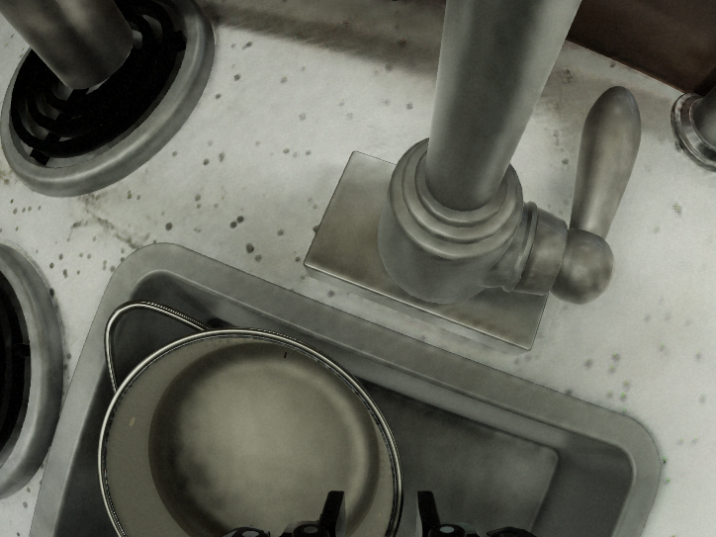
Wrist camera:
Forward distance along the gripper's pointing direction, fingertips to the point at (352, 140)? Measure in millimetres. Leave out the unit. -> 13
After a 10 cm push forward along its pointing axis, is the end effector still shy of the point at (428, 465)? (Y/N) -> N
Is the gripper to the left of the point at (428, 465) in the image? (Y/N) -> Y
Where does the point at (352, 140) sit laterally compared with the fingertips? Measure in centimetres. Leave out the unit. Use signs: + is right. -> -1.2
